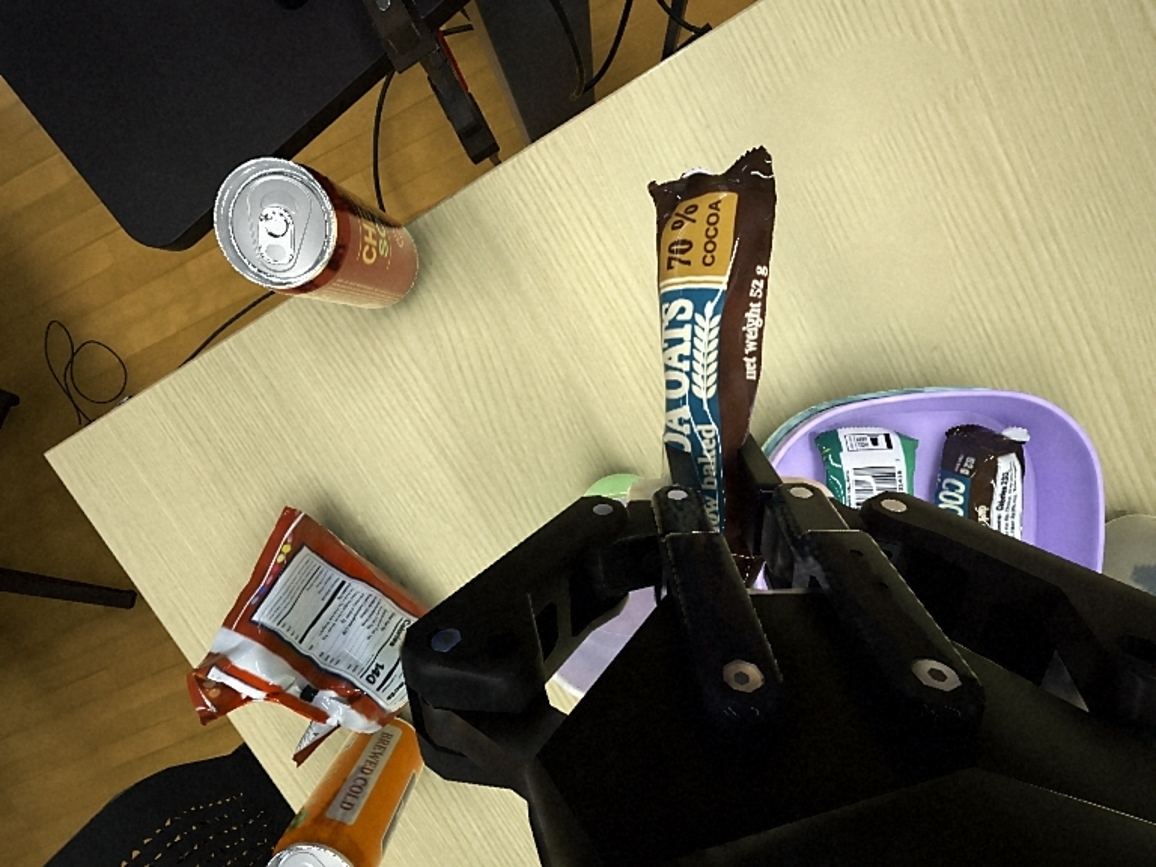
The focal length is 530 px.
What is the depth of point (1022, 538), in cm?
31.5
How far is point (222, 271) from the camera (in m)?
1.058
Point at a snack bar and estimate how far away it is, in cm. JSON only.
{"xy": [715, 340], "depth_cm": 15.0}
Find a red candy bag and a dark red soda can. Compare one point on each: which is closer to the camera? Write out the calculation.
Red candy bag: at (292, 602), depth ~ 30.8 cm
Dark red soda can: at (304, 229), depth ~ 23.1 cm
Depths: 23.1 < 30.8
Answer: dark red soda can
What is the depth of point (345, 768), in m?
0.328
